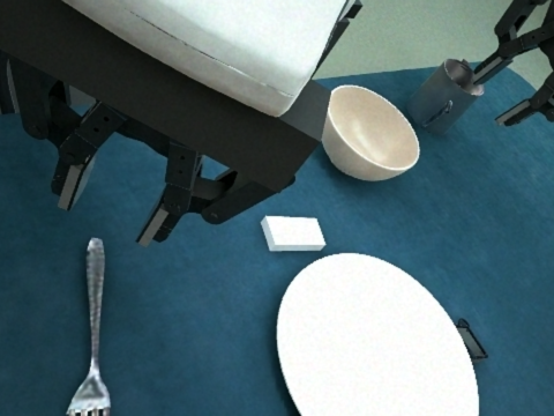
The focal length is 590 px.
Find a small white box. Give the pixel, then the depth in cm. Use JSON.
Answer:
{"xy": [293, 238], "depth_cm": 54.7}

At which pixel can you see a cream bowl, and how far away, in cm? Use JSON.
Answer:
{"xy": [358, 135], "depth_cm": 69.0}

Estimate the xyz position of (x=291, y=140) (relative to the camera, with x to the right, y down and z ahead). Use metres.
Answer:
(0.004, -0.019, 0.164)

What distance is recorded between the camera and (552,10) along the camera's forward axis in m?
0.496

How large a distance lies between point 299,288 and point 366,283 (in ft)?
0.275

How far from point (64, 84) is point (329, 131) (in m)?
0.365

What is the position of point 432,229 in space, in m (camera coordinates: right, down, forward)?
(0.179, 0.025, 0.672)

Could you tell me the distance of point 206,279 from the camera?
1.609 ft

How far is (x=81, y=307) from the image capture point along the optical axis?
0.428 m

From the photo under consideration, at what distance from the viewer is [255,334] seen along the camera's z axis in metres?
0.482

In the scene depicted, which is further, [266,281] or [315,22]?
[266,281]

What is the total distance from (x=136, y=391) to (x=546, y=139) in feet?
2.642

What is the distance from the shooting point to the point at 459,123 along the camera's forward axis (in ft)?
2.782

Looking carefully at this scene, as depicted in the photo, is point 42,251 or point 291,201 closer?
point 42,251

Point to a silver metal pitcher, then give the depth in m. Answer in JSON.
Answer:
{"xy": [443, 95], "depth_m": 0.750}

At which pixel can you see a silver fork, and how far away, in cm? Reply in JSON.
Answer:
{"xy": [95, 386], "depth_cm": 39.4}

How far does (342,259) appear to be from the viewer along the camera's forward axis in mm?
552

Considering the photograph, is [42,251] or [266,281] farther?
[266,281]

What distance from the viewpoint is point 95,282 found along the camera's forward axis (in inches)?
17.17

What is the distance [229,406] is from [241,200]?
8.51 inches

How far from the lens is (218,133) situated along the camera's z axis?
168 mm
